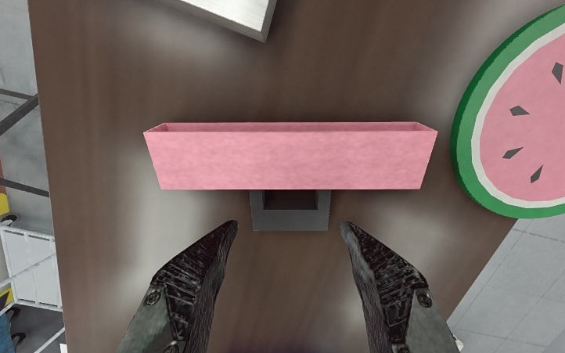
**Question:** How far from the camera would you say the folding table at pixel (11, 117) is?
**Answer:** The distance from the camera to the folding table at pixel (11, 117) is 31.5 inches.

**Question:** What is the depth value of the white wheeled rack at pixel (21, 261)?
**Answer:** The distance from the camera to the white wheeled rack at pixel (21, 261) is 47.4 inches.

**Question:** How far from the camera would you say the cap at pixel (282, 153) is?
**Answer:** The cap at pixel (282, 153) appears at a camera distance of 4.7 inches.

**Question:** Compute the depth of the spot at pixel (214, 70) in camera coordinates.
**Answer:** In this image, the depth of the spot at pixel (214, 70) is roughly 5.2 inches.

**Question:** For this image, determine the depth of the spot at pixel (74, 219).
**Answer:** From the lens, the spot at pixel (74, 219) is about 6.6 inches away.

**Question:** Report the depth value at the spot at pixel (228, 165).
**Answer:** The spot at pixel (228, 165) is at a depth of 4.9 inches.

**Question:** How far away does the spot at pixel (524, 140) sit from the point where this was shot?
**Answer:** The range from the camera to the spot at pixel (524, 140) is 5.2 inches.

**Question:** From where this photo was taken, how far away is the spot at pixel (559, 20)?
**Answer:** In this image, the depth of the spot at pixel (559, 20) is roughly 4.4 inches.

